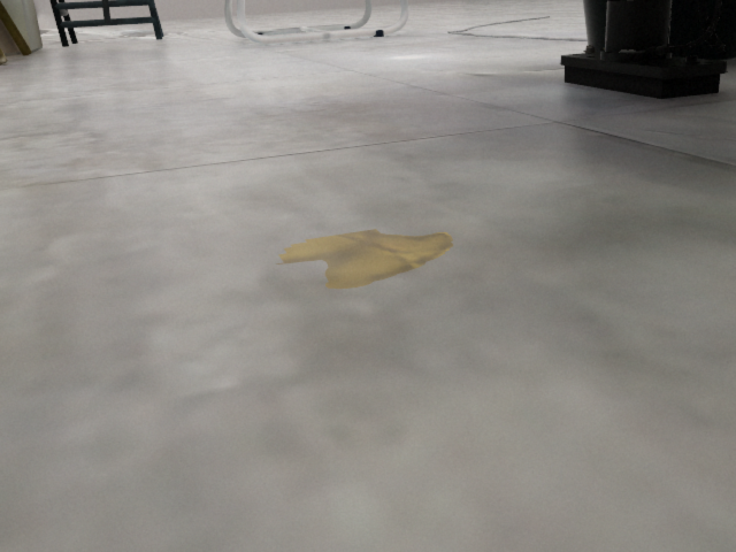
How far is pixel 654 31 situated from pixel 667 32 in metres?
0.019

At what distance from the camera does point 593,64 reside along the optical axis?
794 mm

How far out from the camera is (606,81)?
30.81 inches

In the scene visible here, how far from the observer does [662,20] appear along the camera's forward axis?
2.431 feet

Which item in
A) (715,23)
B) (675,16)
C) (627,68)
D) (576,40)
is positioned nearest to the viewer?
(715,23)

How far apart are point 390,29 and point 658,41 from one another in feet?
4.566

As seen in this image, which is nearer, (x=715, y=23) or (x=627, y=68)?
(x=715, y=23)

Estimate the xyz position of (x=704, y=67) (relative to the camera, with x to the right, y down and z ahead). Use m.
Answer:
(0.310, -0.193, 0.691)

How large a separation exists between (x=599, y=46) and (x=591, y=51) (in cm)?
18.3

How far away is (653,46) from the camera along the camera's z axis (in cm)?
73.7

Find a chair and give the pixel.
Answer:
[330, 32]

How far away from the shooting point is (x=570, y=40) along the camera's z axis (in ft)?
4.772

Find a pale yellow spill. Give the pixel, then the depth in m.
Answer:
(351, 268), 0.316 m

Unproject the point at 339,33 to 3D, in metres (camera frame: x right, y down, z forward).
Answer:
(-0.076, -0.653, 2.019)

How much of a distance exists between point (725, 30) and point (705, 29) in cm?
27.6

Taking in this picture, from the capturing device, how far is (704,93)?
71.2 cm

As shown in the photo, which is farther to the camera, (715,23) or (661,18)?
(661,18)

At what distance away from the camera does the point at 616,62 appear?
0.754 metres

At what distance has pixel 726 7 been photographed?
92.6 centimetres
